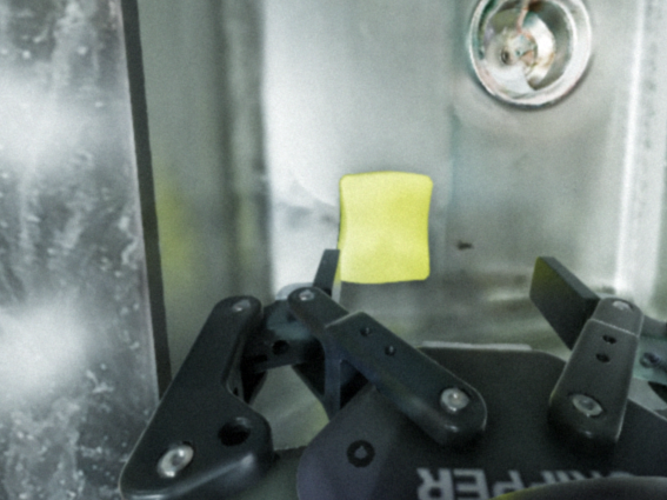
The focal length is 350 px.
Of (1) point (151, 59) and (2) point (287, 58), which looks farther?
(2) point (287, 58)

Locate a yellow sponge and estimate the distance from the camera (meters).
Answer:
[387,254], 0.285 meters

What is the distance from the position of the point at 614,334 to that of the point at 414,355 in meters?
0.05

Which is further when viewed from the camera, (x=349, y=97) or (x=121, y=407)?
(x=349, y=97)

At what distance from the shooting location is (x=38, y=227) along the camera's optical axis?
165 mm

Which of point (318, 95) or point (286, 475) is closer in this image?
point (286, 475)

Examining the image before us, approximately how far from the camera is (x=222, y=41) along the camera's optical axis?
0.25m

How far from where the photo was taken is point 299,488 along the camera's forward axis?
0.07 meters

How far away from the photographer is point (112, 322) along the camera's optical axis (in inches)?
6.89

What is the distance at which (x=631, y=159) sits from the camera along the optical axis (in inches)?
11.32

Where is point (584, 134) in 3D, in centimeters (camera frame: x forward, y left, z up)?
(29.1, -23.4, 10.8)

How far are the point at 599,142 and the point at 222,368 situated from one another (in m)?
0.36

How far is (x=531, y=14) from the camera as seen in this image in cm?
29.5

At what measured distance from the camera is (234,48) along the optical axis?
265 millimetres

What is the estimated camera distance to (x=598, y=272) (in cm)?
31.7

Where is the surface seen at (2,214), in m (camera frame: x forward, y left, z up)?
(0.164, 0.138, 0.017)

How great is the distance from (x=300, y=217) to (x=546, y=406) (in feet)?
0.81

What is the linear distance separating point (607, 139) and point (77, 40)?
387 millimetres
